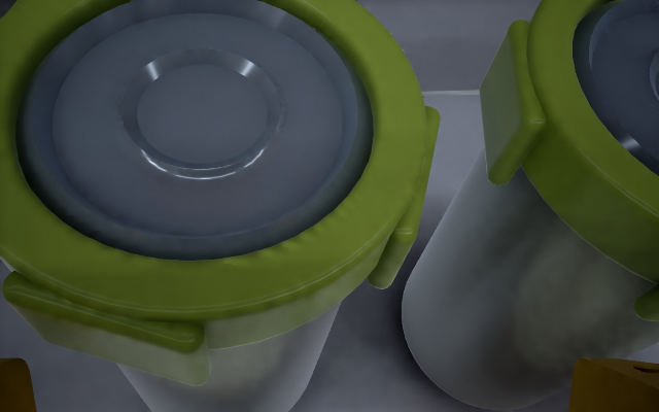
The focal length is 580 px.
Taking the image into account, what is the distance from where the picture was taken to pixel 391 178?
0.083 meters

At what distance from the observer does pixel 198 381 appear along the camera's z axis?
8.3 centimetres

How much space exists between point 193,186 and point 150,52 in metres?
0.027

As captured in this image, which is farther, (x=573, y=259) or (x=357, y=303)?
(x=357, y=303)

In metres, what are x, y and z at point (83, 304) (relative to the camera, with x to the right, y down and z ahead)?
(-0.030, 0.012, 0.070)

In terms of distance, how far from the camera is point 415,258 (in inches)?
8.78

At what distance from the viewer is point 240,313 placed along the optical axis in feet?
0.234

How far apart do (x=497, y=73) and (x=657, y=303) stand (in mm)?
50

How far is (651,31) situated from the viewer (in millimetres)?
114

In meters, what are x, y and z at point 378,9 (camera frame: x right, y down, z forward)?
(0.025, -0.099, 0.293)

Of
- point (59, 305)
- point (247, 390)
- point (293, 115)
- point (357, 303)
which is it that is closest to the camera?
point (59, 305)

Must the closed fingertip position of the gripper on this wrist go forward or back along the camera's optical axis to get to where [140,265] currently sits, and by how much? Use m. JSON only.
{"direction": "back", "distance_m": 0.021}

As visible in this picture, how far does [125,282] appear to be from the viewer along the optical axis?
7.0 cm

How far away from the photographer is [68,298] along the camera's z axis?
0.070 metres

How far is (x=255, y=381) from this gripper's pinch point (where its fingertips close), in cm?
3.1

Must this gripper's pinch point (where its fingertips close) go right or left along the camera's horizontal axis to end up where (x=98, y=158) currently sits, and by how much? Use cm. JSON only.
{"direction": "left", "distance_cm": 2.9}

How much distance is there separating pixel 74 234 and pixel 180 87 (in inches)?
1.19

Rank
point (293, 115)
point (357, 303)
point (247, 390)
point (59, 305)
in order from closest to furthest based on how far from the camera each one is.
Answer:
point (59, 305)
point (293, 115)
point (247, 390)
point (357, 303)

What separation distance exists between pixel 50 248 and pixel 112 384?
13.1cm

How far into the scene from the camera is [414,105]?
9.1 cm

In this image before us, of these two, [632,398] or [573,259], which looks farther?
[573,259]

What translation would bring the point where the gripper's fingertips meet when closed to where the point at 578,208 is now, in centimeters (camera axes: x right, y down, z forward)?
(4.5, -2.8, 0.3)

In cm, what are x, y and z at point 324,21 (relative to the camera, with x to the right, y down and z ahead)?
(-0.1, -3.2, 10.0)

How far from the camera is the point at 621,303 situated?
11.1 centimetres

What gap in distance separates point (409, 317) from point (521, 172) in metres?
0.091

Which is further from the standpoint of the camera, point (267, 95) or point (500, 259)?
point (500, 259)
